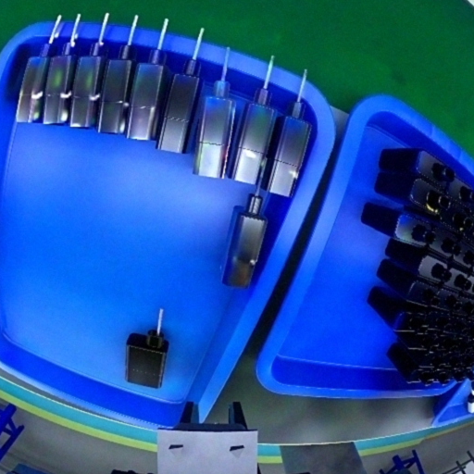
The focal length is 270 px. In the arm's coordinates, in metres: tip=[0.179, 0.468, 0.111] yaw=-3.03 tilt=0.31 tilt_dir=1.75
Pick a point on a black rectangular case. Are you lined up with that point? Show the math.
Black rectangular case: pixel (147, 362)
Going straight down, the gripper lands at: (212, 313)
Offset right in the image ~ -0.067 m
Offset up in the image ~ -0.045 m
Image right, in the arm's axes = (cos(yaw), sin(yaw)) = (cos(-3.03), sin(-3.03)) = (-0.994, -0.111)
Image up, in the arm's axes = (-sin(yaw), cos(yaw)) = (0.111, -0.994)
Move = offset right * image right + offset up * image up = -0.067 * (-0.994, -0.111) + (-0.045) * (0.111, -0.994) = (0.062, 0.052) m
Goal = tip + move = (0.179, 0.468) + (0.062, 0.052) = (0.241, 0.520) m
Length of the move = sqrt(0.062**2 + 0.052**2) = 0.081 m
Lined up (within 0.02 m)? 0.081 >= 0.02, so no
